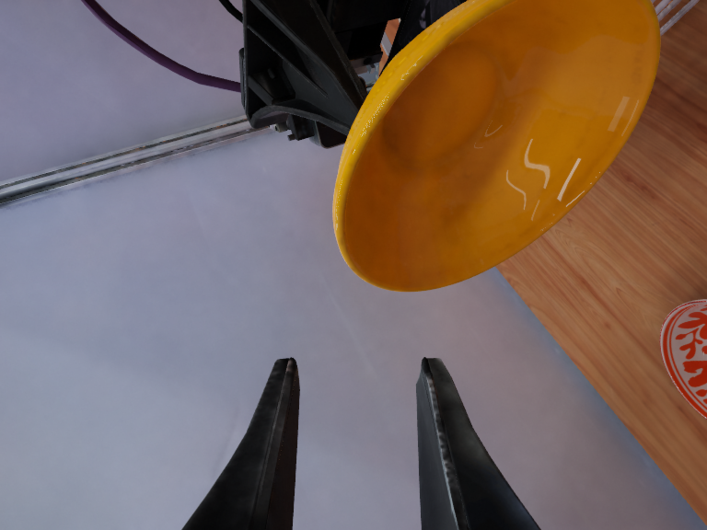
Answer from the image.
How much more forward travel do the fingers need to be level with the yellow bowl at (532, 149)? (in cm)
roughly 11.0 cm

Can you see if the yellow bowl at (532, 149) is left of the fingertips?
no

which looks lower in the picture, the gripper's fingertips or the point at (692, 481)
the point at (692, 481)

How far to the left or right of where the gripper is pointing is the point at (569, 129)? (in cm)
8.8 cm to the right

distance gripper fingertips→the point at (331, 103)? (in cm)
roughly 13.2 cm

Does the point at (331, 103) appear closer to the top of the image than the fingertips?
yes

